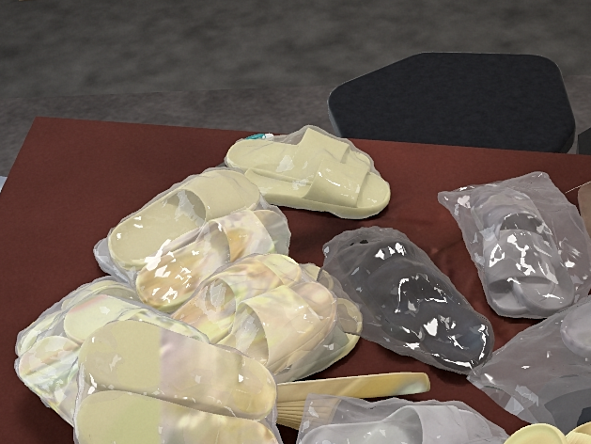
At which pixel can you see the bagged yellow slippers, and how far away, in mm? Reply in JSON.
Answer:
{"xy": [304, 159], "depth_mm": 1674}

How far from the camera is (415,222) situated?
163.9 cm

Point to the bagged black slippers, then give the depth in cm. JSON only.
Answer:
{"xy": [362, 273], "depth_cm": 145.0}

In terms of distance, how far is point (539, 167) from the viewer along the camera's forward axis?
1.71 m

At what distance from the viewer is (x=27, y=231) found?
172.8 centimetres

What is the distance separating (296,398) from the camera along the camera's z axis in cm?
128.8

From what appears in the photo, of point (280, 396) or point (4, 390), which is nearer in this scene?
point (280, 396)

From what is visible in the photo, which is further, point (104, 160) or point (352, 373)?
point (104, 160)

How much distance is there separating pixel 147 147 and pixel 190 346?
0.72 m

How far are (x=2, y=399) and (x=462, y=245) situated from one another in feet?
2.44

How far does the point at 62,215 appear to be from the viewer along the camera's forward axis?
1.75 meters

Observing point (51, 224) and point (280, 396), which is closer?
point (280, 396)

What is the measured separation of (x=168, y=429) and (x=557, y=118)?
1.13 metres

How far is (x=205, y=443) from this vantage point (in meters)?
1.18

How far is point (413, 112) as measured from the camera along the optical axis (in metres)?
2.03

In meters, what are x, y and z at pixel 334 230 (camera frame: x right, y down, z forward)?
(0.064, 0.015, 1.646)

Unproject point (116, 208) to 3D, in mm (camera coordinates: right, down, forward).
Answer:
(-317, -24, 1750)

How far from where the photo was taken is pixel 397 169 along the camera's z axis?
1.75m

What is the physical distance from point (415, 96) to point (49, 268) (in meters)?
0.85
